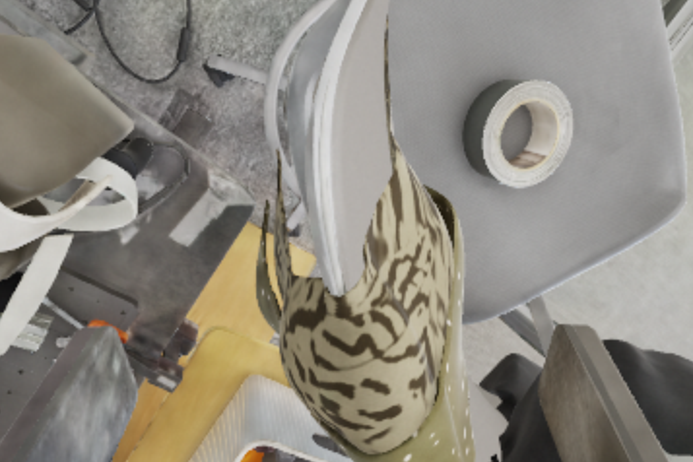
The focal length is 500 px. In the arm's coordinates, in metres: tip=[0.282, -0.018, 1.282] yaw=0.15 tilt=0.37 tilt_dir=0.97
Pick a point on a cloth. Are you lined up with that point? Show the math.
Cloth: at (395, 323)
Going straight down, the gripper lands at: (226, 103)
Offset right in the picture ≈ 0.036 m
Offset up in the picture ≈ -0.037 m
Picture right, in the arm's axes = (cos(yaw), sin(yaw)) = (cos(0.15), sin(0.15)) = (0.989, 0.149)
Picture up, in the arm's axes = (-sin(yaw), cos(yaw)) = (-0.149, 0.989)
Move = offset right × picture right + offset up × picture up = 0.036 × (0.989, 0.149) + (-0.037) × (-0.149, 0.989) = (0.041, -0.031) m
Target = tip + move = (0.282, -0.018) + (0.041, -0.031) = (0.323, -0.049) m
Length of the move = √(0.041² + (-0.031)²) = 0.051 m
Lined up (within 0.02 m)? 0.051 ≥ 0.02, so no
